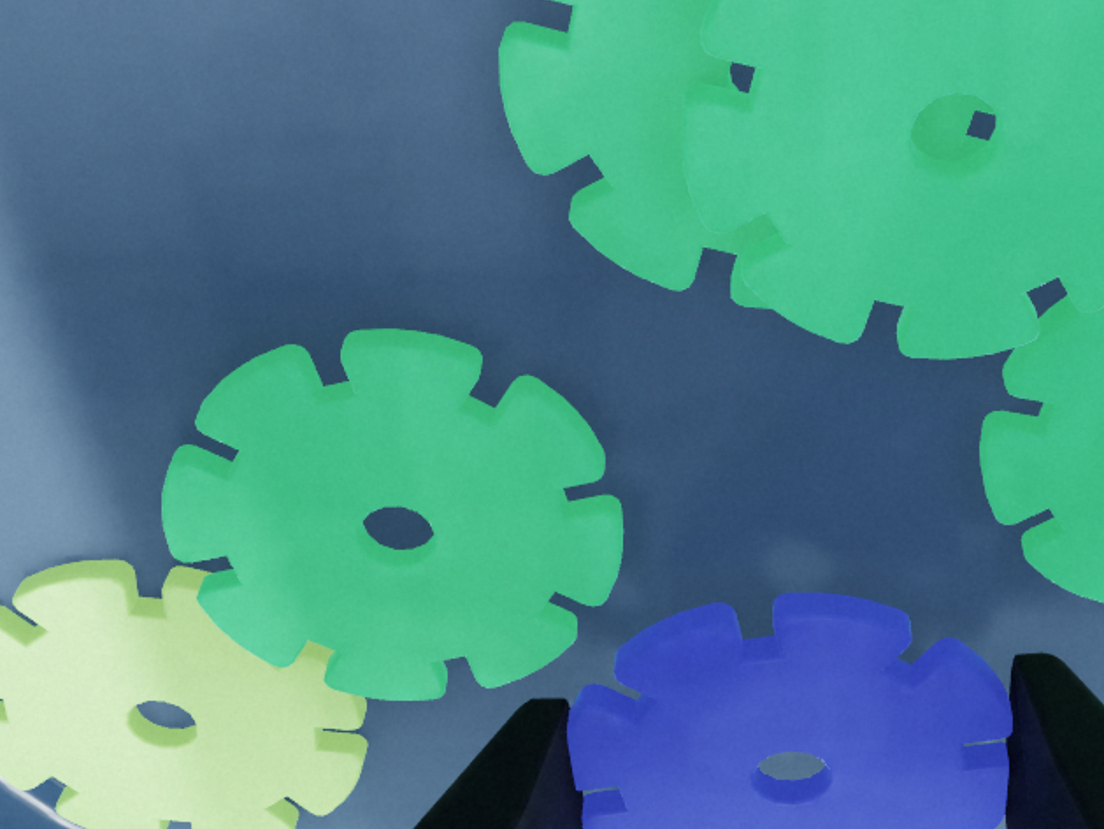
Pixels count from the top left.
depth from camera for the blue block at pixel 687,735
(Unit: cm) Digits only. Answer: 10.9
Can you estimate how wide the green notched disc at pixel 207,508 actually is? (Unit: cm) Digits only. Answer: 2.8
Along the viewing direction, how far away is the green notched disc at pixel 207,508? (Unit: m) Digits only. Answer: 0.112
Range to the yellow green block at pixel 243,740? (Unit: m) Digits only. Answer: 0.130
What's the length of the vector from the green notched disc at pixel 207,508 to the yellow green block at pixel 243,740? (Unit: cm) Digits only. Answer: 2.7
